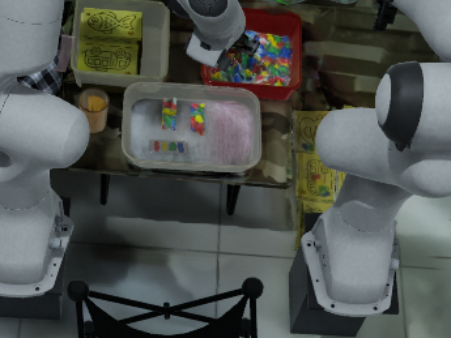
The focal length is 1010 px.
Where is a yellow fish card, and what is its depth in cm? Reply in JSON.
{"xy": [101, 18], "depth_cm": 209.2}
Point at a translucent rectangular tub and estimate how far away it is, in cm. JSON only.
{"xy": [140, 89], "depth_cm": 203.7}
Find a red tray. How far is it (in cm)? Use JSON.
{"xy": [262, 18], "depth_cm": 214.5}
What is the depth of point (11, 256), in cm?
177.4
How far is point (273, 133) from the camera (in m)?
2.057
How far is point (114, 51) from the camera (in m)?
2.053
